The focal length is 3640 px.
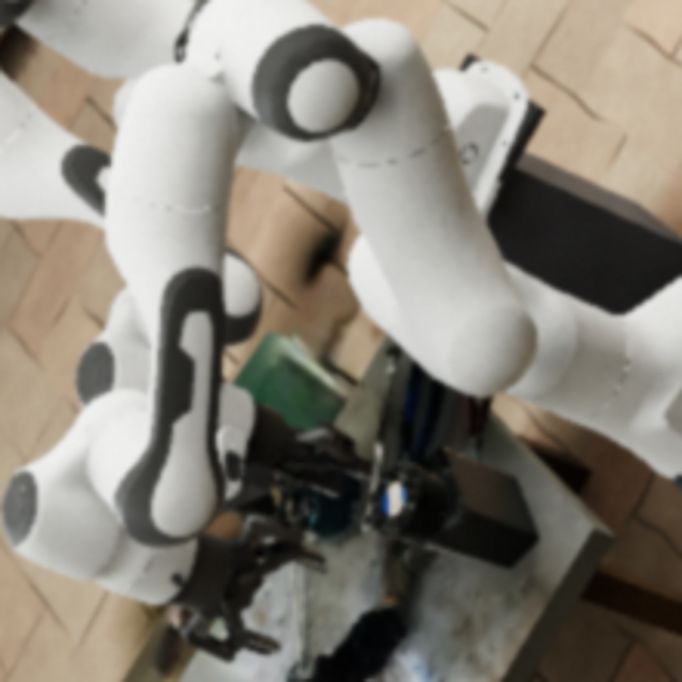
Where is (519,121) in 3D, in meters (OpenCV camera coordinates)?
(0.196, -0.240, 3.978)

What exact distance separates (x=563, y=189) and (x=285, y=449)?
0.489m

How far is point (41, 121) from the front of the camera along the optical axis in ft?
11.976

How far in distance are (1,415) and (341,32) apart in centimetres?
215.7

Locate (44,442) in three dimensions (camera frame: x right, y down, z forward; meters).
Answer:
(-0.415, 0.143, 5.125)

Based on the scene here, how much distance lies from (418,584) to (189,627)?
0.477 m

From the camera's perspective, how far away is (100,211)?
3.626 metres

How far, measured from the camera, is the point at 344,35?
317.4cm

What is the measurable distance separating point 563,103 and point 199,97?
1332 millimetres

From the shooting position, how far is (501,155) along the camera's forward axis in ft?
13.070

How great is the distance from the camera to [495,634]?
3750mm

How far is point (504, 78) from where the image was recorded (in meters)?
4.025

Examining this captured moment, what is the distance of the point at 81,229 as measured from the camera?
17.165ft

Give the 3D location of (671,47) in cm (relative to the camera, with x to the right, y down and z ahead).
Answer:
(39.2, -34.8, 431.9)

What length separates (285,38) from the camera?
3.147 meters

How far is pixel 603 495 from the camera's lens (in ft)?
13.678
